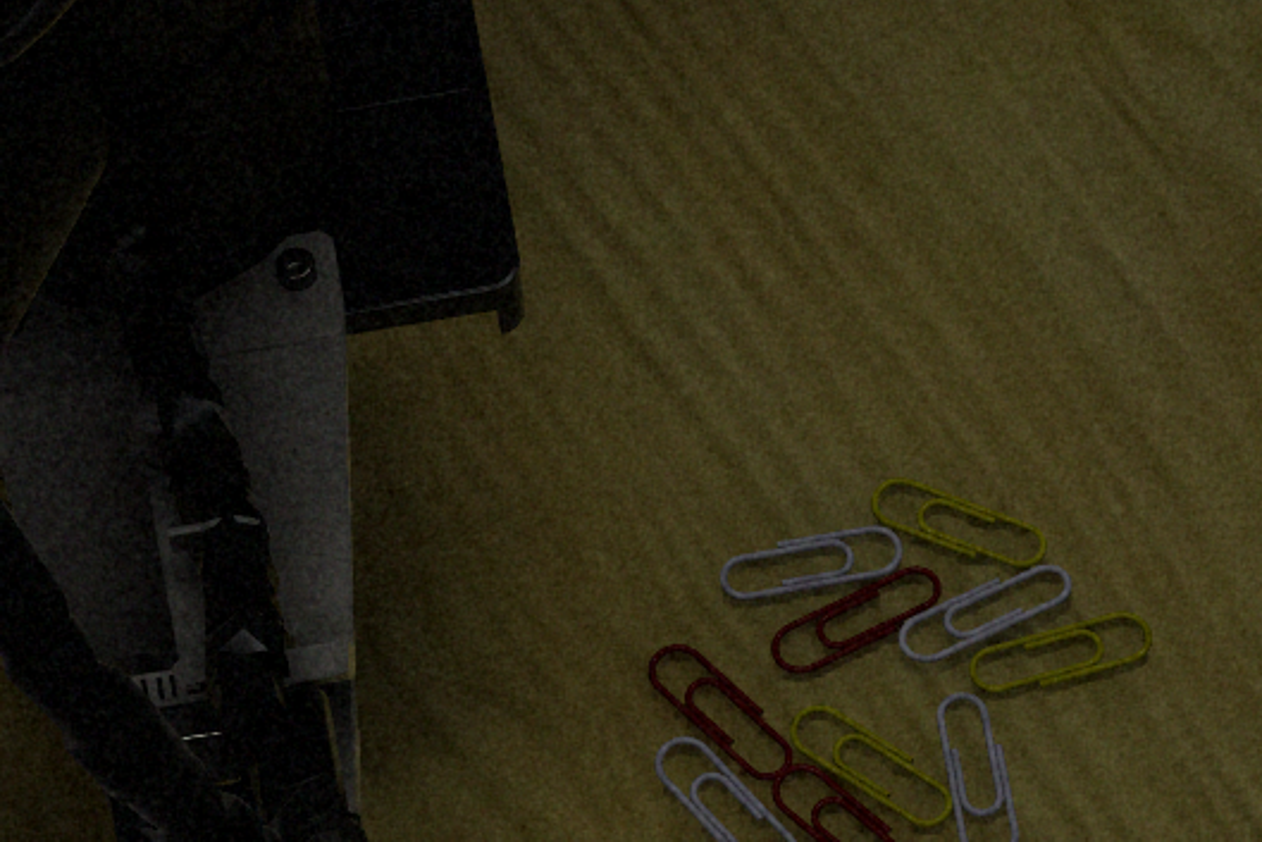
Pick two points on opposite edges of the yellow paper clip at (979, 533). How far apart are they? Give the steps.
Physical size ≈ 2.9 cm
Opposite edges: (873, 493), (1044, 558)
Apparent size = √((1044 - 873)² + (558 - 493)²) = 183 px
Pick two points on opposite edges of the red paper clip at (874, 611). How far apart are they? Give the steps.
Physical size ≈ 2.9 cm
Opposite edges: (773, 660), (939, 581)
Apparent size = √((939 - 773)² + (660 - 581)²) = 184 px
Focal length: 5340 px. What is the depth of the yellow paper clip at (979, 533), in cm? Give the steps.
Distance = focal length × physical size / apparent size = 5340 × 2.9 / 183 = 84.6 cm
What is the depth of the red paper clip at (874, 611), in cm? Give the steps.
Distance = focal length × physical size / apparent size = 5340 × 2.9 / 184 = 84.2 cm
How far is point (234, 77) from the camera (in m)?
0.689
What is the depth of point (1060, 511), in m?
0.823
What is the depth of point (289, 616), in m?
0.719
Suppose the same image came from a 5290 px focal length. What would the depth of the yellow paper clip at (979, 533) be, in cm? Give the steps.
Distance = focal length × physical size / apparent size = 5290 × 2.9 / 183 = 83.8 cm
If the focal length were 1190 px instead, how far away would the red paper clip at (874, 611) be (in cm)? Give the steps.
Distance = focal length × physical size / apparent size = 1190 × 2.9 / 184 = 18.8 cm
